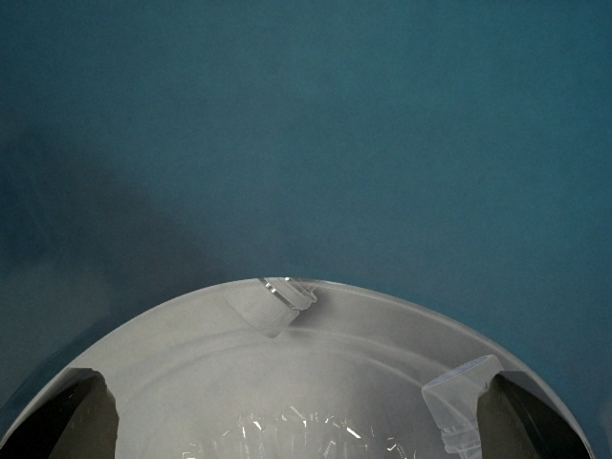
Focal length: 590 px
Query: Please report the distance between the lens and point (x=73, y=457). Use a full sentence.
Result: Along the camera's viewing axis, point (x=73, y=457) is 7.9 cm out.
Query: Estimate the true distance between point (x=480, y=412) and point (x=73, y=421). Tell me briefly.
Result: Straight-line distance, point (x=480, y=412) to point (x=73, y=421): 6.1 cm.
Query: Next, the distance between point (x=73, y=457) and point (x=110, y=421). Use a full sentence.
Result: Point (x=73, y=457) and point (x=110, y=421) sit about 1.3 cm from each other.
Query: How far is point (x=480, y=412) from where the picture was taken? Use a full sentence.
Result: From the lens, point (x=480, y=412) is about 9.5 cm away.
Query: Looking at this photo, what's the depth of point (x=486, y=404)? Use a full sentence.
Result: Looking through the camera, point (x=486, y=404) is about 9.2 cm away.
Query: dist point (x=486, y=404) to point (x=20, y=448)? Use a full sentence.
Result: From point (x=486, y=404) to point (x=20, y=448) it is 6.6 cm.
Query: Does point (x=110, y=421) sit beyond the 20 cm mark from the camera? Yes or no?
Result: no
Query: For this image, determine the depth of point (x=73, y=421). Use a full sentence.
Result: Point (x=73, y=421) appears at a camera distance of 7.9 cm.
